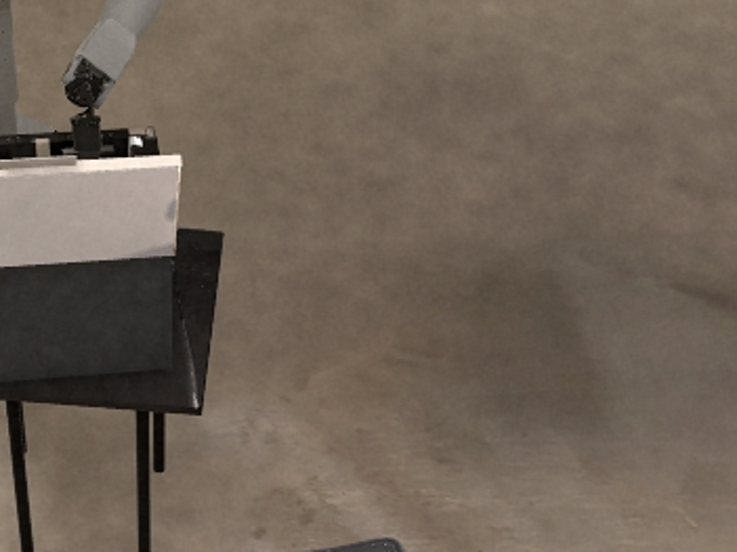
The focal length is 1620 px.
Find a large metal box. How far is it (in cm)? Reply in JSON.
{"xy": [43, 244], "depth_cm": 305.3}
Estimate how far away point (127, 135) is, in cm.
338.2
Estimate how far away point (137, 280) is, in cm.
327.3
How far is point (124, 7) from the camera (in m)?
3.307
